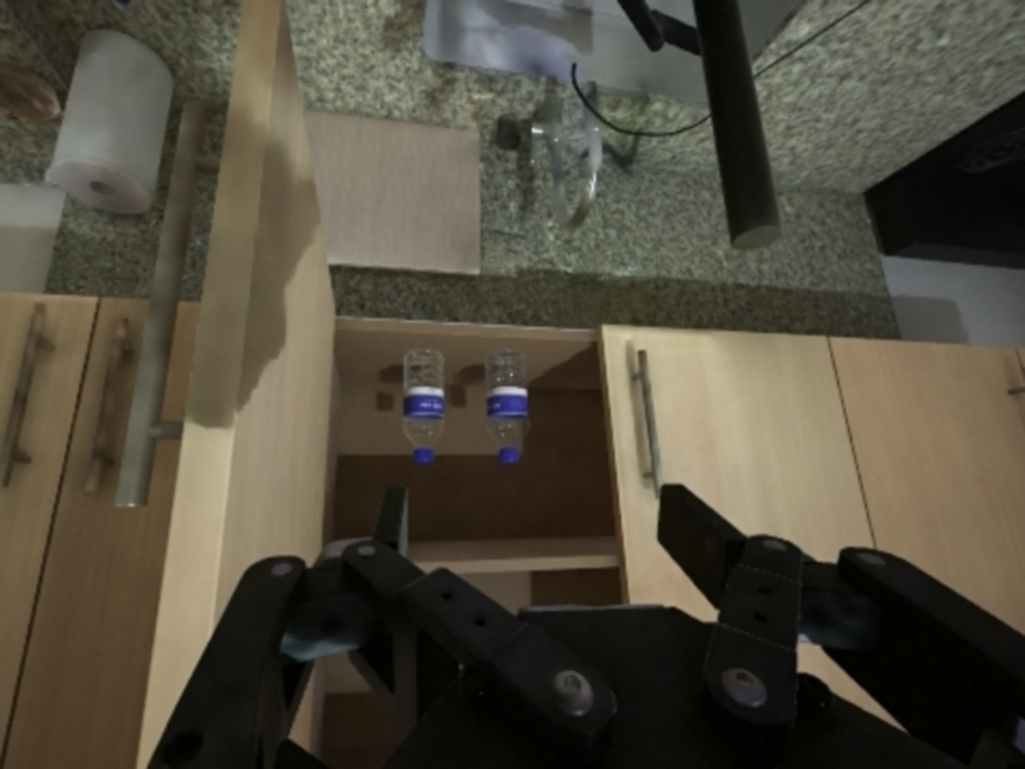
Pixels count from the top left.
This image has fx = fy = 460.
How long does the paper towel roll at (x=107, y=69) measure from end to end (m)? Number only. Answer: 0.317
